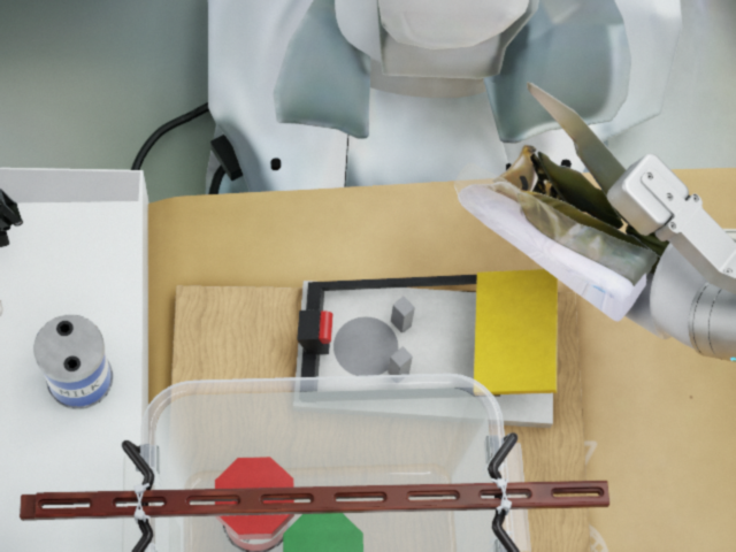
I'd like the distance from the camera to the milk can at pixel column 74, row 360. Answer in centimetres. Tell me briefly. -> Somewhere near 122 centimeters.
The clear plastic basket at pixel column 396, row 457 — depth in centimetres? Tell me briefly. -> 127 centimeters or so.
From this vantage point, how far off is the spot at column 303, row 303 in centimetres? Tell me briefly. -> Looks like 133 centimeters.
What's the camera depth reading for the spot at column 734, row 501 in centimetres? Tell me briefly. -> The camera is 130 centimeters from the spot at column 734, row 501.
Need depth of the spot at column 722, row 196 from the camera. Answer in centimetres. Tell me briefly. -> Around 142 centimeters.
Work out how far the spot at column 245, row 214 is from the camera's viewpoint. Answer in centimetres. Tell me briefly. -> Somewhere near 140 centimeters.
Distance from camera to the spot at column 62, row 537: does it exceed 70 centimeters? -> Yes
